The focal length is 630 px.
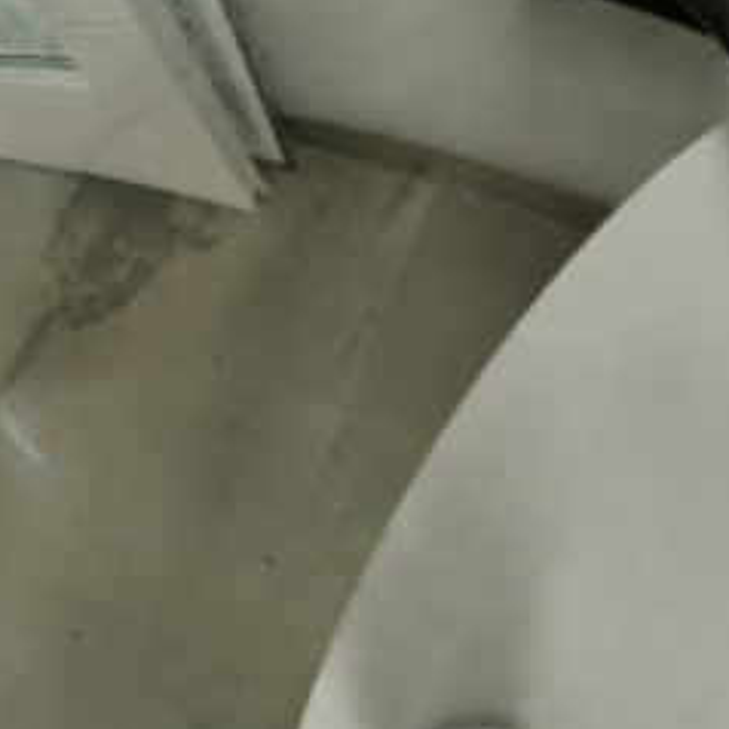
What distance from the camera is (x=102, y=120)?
34.45 inches

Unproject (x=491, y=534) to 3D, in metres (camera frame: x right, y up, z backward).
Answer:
(0.034, -0.046, -0.164)

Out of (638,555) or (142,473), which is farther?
(142,473)

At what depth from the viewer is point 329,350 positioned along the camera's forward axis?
95.6 centimetres

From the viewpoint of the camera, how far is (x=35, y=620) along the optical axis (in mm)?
923

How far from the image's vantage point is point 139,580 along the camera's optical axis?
91.1 cm

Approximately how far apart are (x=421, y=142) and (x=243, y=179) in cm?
27.7

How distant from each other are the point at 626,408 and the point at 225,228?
0.96 meters

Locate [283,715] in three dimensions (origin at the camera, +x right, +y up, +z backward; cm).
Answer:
(-13.6, -51.3, -82.4)

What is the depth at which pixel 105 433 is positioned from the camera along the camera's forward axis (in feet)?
3.23

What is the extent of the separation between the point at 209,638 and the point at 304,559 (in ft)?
0.66

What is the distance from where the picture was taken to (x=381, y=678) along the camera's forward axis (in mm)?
158

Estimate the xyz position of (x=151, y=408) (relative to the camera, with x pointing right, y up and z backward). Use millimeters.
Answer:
(-347, -64, -979)

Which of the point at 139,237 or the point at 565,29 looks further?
the point at 139,237

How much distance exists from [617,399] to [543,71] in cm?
60.2

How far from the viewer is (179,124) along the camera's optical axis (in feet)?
2.66

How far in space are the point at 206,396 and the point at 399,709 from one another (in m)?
0.85

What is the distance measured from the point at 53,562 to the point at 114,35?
803 mm

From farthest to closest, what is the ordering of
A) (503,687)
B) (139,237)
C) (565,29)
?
(139,237)
(565,29)
(503,687)

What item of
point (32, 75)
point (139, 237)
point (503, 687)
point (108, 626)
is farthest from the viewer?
point (139, 237)

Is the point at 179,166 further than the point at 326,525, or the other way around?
the point at 179,166

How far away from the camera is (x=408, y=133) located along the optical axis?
0.89m

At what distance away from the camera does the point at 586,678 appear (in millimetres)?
149
